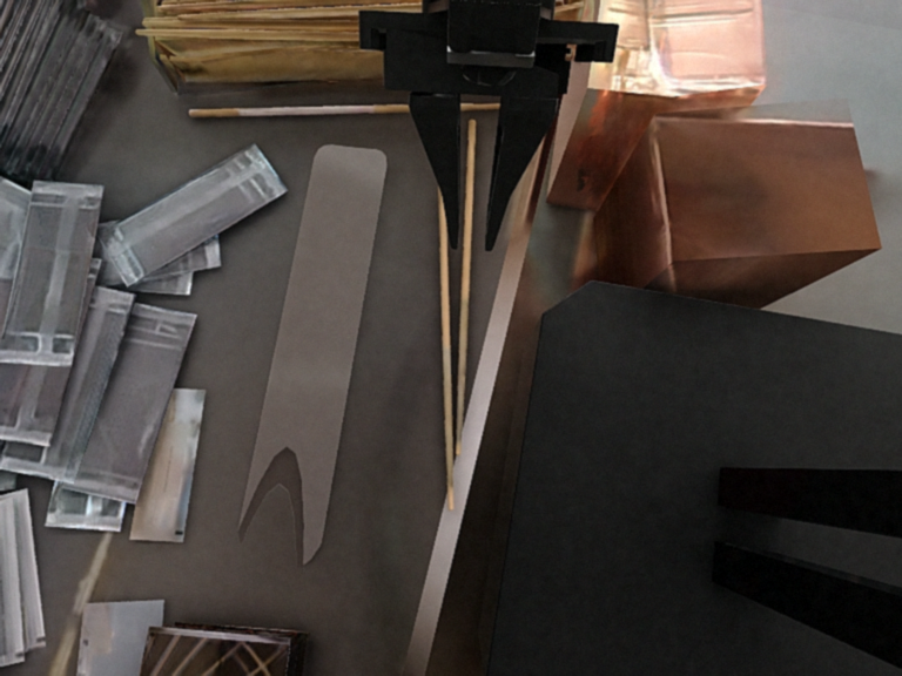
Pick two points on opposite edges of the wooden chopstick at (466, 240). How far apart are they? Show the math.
Actual size ≈ 23.8 cm
Opposite edges: (458, 455), (472, 119)
Size in the image = √((472 - 458)² + (455 - 119)²) = 336 px
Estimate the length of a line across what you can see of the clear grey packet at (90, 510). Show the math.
Actual size ≈ 4.9 cm
Opposite edges: (49, 502), (123, 518)
Size in the image = √((123 - 49)² + (518 - 502)²) = 76 px
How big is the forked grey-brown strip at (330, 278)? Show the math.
Actual size ≈ 24.2 cm
Opposite edges: (288, 492), (357, 148)
Size in the image = √((357 - 288)² + (492 - 148)²) = 351 px
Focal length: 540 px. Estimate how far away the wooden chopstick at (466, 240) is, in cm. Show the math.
Depth = focal length × actual size / size in the image = 540 × 23.8 / 336 = 38.2 cm
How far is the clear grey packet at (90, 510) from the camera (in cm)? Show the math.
Depth = focal length × actual size / size in the image = 540 × 4.9 / 76 = 34.8 cm
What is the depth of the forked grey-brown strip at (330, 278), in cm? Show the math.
Depth = focal length × actual size / size in the image = 540 × 24.2 / 351 = 37.2 cm
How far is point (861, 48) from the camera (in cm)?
115.7
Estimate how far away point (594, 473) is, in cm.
71.6
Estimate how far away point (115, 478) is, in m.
0.335
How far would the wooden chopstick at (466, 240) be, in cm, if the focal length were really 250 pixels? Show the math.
Depth = focal length × actual size / size in the image = 250 × 23.8 / 336 = 17.7 cm
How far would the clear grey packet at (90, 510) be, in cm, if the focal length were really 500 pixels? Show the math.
Depth = focal length × actual size / size in the image = 500 × 4.9 / 76 = 32.2 cm
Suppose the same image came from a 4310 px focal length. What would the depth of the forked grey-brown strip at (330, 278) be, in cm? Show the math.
Depth = focal length × actual size / size in the image = 4310 × 24.2 / 351 = 297.2 cm
